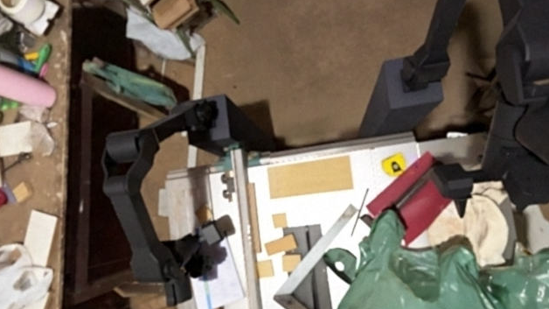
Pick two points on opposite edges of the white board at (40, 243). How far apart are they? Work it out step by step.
Real span ≈ 18.8 cm
Endpoints: (35, 265), (48, 212)
Apparent span = √((48 - 35)² + (265 - 212)²) = 55 px
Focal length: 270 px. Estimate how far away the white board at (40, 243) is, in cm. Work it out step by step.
Depth = focal length · real span / apparent span = 270 · 18.8 / 55 = 92.3 cm
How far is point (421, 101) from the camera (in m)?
0.757
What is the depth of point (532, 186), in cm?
34.7
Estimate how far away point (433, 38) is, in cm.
56.3
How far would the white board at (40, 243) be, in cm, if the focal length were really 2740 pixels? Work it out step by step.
Depth = focal length · real span / apparent span = 2740 · 18.8 / 55 = 936.6 cm
